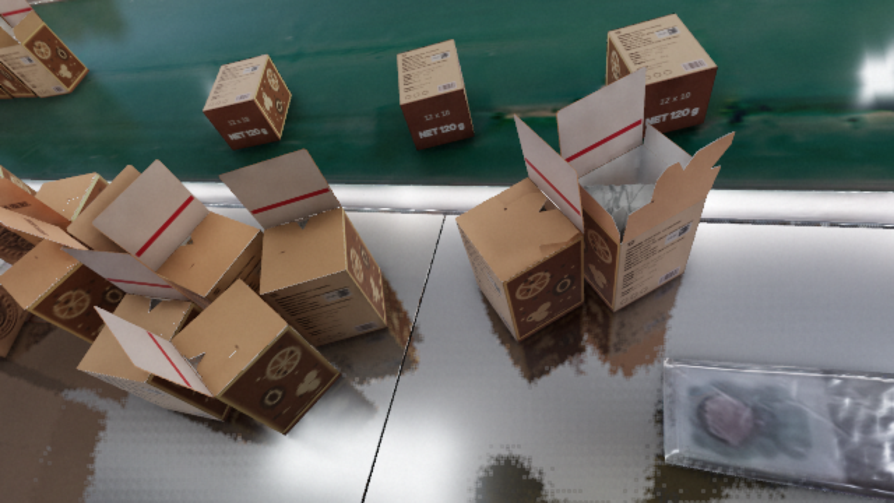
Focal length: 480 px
What is the real-world size of the closed tan box located at (423, 74) at its longest?
=> About 0.124 meters
Verify: width of the tan box located at (338, 267) > 0.052 meters?
=> Yes
The clear plastic bag or the closed tan box located at (423, 74): which one is nearer the camera?
=> The clear plastic bag
Tell me how wide the closed tan box located at (423, 74) is.
=> About 0.075 meters
What's the range from the camera to the tan box located at (338, 267)?
=> About 0.383 meters
